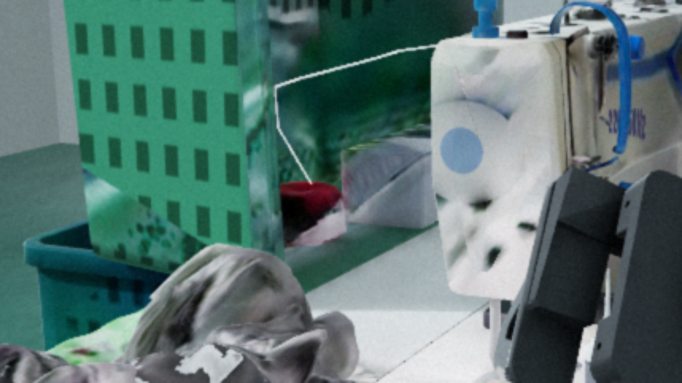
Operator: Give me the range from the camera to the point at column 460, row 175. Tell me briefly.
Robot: Close to 801 mm.
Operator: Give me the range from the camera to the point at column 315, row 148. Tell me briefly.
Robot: Close to 1527 mm.
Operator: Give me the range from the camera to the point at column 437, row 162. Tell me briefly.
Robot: Close to 807 mm.
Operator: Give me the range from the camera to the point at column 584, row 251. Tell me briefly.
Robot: Close to 385 mm.
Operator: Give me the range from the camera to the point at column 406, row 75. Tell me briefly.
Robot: Close to 1472 mm.
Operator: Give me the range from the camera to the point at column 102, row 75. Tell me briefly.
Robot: Close to 1115 mm.
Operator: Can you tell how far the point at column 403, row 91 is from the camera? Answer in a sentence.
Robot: That's 1478 mm.
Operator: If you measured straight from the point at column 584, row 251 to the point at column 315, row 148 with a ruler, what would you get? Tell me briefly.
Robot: Best guess: 1148 mm.
